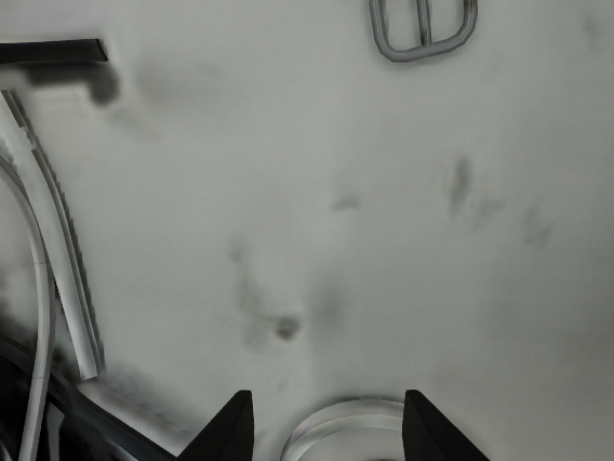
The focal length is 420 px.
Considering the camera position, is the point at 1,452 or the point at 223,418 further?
the point at 1,452

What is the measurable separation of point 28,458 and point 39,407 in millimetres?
14

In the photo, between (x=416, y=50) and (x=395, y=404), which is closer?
(x=416, y=50)

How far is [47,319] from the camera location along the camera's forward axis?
0.418ft

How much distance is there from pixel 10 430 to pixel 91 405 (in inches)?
1.03

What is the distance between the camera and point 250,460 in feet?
0.314

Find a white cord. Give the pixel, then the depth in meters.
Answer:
[40,249], 0.122 meters

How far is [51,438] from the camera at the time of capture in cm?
14.0

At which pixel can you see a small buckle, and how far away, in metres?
[450, 43], 0.090 metres

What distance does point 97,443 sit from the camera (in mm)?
156

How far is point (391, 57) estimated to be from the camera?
0.093 m

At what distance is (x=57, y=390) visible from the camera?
5.39 inches

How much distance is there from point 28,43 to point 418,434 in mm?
122

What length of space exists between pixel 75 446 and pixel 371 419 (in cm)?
10.1

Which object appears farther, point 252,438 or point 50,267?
point 50,267

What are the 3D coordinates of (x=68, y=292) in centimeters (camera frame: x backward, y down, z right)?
(-12.8, 1.9, -7.1)

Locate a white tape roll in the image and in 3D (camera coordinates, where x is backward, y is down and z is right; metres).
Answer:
[307,435], at (-0.139, 0.068, 0.000)

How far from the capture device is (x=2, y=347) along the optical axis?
5.28 inches

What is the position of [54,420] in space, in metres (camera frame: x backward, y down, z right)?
(-0.140, 0.062, -0.083)

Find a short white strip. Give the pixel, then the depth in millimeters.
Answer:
(53, 214), 118 millimeters

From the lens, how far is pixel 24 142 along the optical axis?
110mm
